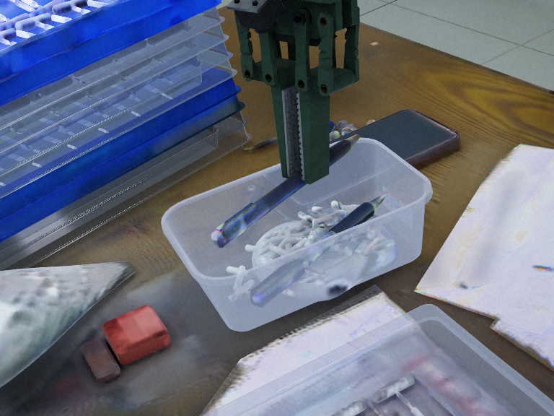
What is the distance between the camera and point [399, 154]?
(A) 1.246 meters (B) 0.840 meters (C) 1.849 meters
(B)
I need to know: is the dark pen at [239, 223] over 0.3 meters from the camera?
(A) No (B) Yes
(B)
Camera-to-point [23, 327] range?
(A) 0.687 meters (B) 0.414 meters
(A)
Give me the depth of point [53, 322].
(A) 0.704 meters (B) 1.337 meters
(A)
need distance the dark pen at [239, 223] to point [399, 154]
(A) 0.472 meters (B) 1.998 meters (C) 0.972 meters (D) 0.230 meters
(D)
